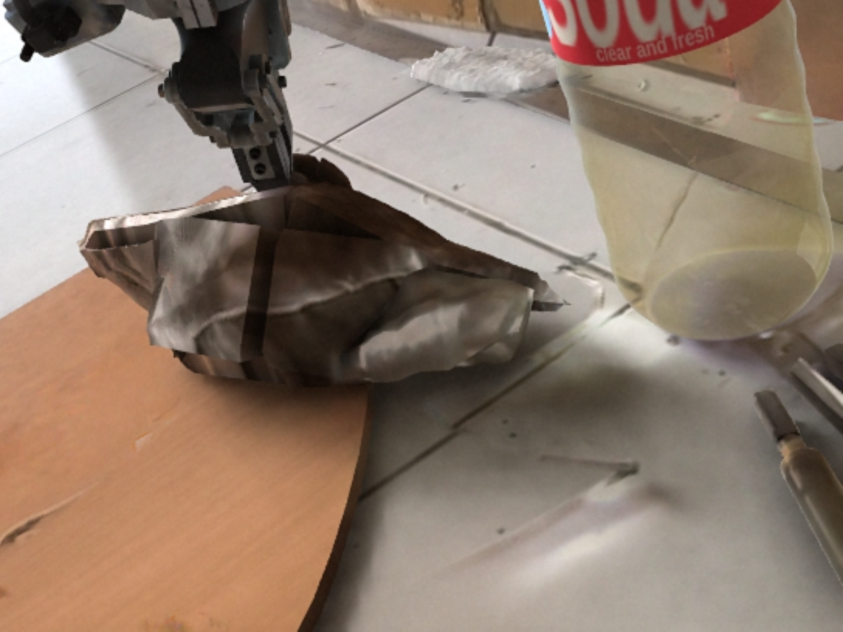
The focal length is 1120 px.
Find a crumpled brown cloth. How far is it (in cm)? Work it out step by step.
Pixel: (329, 245)
Edge pixels: (108, 279), (504, 261)
Span in pixels = √((504 - 108)² + (279 - 261)²) = 396 px
Physical span ≈ 18.0 cm
Distance = focal length · physical span / span in pixels = 1120 · 18.0 / 396 = 50.9 cm
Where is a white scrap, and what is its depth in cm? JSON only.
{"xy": [526, 70], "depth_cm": 70.0}
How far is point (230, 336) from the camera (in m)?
0.471
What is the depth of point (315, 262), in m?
0.468
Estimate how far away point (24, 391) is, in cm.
57.4
